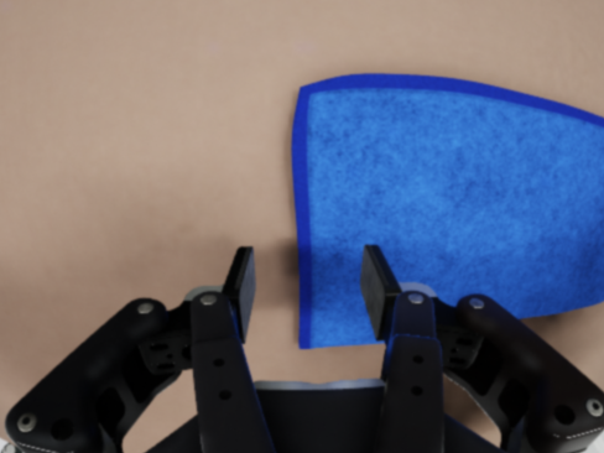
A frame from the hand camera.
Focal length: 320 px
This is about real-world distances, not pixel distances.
- How much is the distance from the point at [541, 202] to the point at [194, 180]? Answer in a sentence.
- In the real scene, the point at [541, 202] and the point at [194, 180] are separated by 185 mm, point to point.
- How much is the distance from the point at [155, 144] to the point at [546, 104]? Answer in a sentence.
- In the real scene, the point at [155, 144] and the point at [546, 104] are separated by 195 mm, point to point.
- How much is the distance from the point at [168, 63] to the point at [457, 29]? Answer in a sentence.
- In the real scene, the point at [168, 63] and the point at [457, 29] are separated by 131 mm, point to point.
- In this picture, how far from the camera is the point at [546, 104]? Answer in a sentence.
- The point at [546, 104] sits 122 mm from the camera.
- Which is more close to camera, the point at [155, 144] or the point at [218, 306]? Answer in a sentence.
- Comparing how far the point at [155, 144] and the point at [218, 306] are from the camera, the nearer is the point at [218, 306].
- Can you tell me which is farther away, the point at [168, 63] or the point at [194, 180]? Answer in a sentence.
- Depth comparison of the point at [168, 63] and the point at [194, 180]: the farther is the point at [194, 180].
- From this vantage point, how far off is the point at [541, 202]? Answer in a sentence.
- In camera coordinates, the point at [541, 202] has a depth of 145 mm.
